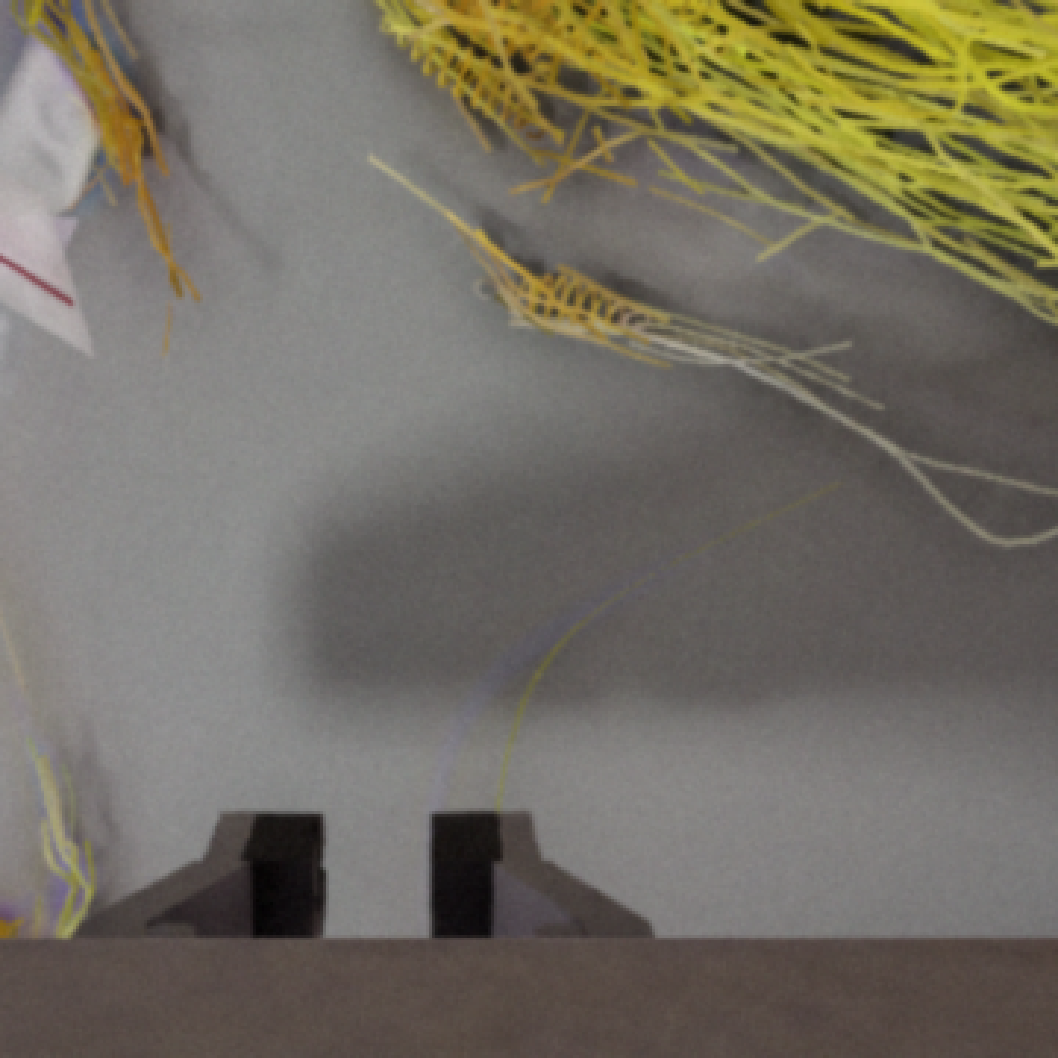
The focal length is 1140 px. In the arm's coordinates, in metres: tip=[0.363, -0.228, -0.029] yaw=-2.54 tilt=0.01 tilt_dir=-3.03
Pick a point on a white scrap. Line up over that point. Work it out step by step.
White scrap: at (42, 116)
Going straight down, the gripper lands at: (387, 727)
Offset right in the image ≈ -0.056 m
Offset up in the image ≈ 0.110 m
Image right, in the arm's axes = (cos(yaw), sin(yaw)) = (cos(-2.54), sin(-2.54)) = (-0.824, -0.566)
Image up, in the arm's axes = (-sin(yaw), cos(yaw)) = (0.566, -0.824)
Move = offset right × image right + offset up × image up = -0.056 × (-0.824, -0.566) + 0.110 × (0.566, -0.824) = (0.108, -0.059) m
New position = tip + move = (0.363, -0.228) + (0.108, -0.059) = (0.471, -0.287) m
Distance to move = √(0.108² + (-0.059)²) = 0.123 m
Lined up to begin with (within 0.02 m)? 0.123 ≥ 0.02, so no
